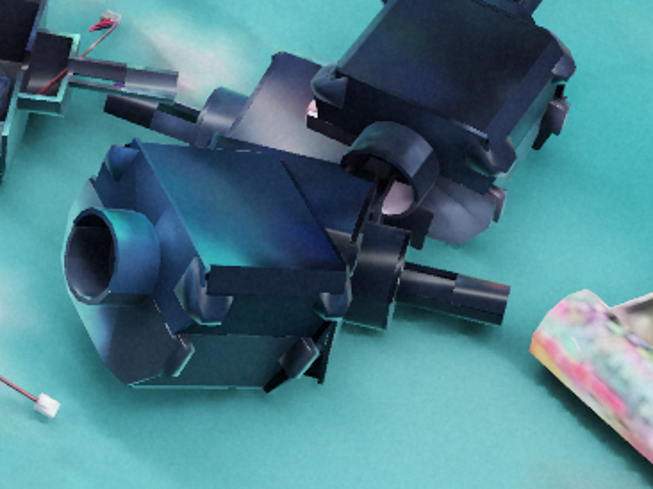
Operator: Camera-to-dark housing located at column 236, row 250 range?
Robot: 80.1 cm.
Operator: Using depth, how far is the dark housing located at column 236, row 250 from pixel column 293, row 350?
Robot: 4.6 cm.
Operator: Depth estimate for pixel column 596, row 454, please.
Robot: 84.9 cm.
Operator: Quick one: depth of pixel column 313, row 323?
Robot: 82.7 cm.
